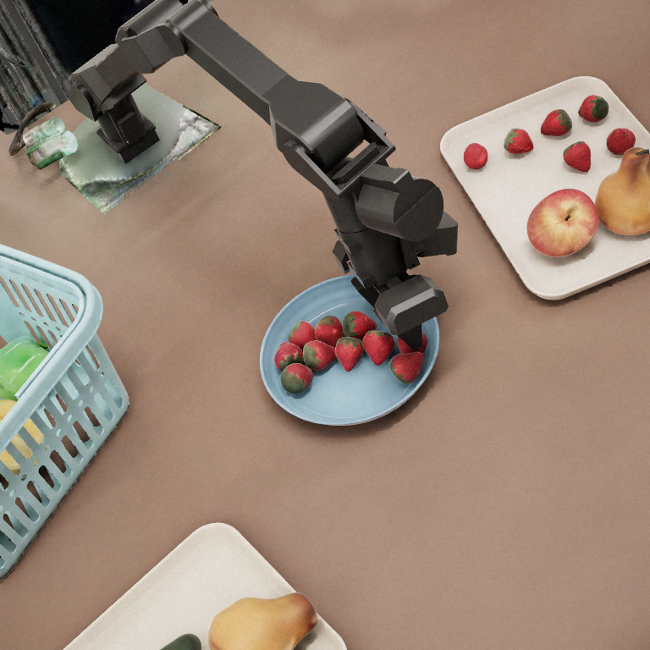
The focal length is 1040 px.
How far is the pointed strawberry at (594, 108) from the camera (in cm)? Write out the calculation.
Real size ≈ 3.2 cm
Opposite edges: (588, 121), (600, 96)
Apparent size = √((600 - 588)² + (121 - 96)²) = 28 px
Distance from the camera = focal length · real size / apparent size = 1040 · 3.2 / 28 = 118.9 cm
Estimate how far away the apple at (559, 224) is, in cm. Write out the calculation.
Real size ≈ 7.8 cm
Opposite edges: (531, 244), (593, 202)
Apparent size = √((593 - 531)² + (244 - 202)²) = 75 px
Distance from the camera = focal length · real size / apparent size = 1040 · 7.8 / 75 = 108.2 cm
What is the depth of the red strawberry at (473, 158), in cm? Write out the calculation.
Real size ≈ 3.1 cm
Opposite edges: (469, 168), (481, 144)
Apparent size = √((481 - 469)² + (168 - 144)²) = 27 px
Distance from the camera = focal length · real size / apparent size = 1040 · 3.1 / 27 = 119.4 cm
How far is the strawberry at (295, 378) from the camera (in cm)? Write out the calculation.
Real size ≈ 3.3 cm
Opposite edges: (285, 389), (307, 367)
Apparent size = √((307 - 285)² + (389 - 367)²) = 31 px
Distance from the camera = focal length · real size / apparent size = 1040 · 3.3 / 31 = 110.7 cm
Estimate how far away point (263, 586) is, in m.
1.003
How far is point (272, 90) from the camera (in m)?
0.982
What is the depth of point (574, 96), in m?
1.302
